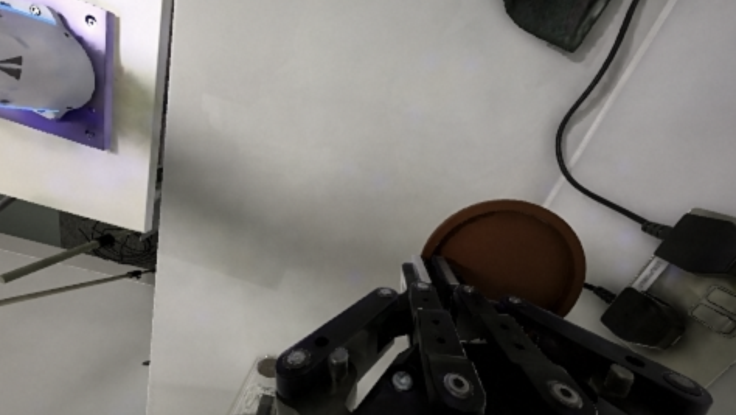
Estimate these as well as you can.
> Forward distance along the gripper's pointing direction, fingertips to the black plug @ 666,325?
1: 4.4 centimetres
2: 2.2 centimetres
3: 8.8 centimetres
1
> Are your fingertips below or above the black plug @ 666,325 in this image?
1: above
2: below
1
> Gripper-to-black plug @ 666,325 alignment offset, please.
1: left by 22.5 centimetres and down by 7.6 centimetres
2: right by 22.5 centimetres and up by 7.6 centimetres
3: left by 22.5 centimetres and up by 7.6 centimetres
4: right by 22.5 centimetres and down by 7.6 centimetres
4
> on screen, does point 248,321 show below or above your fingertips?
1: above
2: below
2
